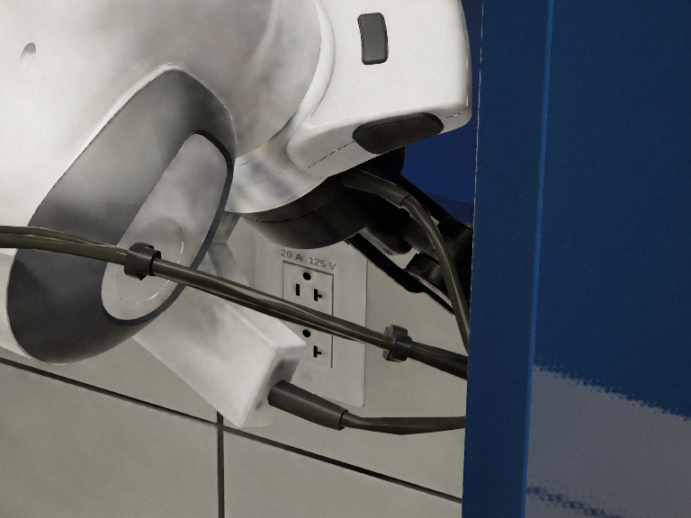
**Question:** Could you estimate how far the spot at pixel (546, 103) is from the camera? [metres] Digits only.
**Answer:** 0.761

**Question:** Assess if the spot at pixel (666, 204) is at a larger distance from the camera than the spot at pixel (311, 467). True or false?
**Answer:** false

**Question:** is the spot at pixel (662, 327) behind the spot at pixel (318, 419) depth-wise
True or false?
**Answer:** false

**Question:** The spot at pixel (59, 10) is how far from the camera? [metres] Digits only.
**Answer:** 1.013

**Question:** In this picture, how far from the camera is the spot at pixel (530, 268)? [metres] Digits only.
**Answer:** 0.787

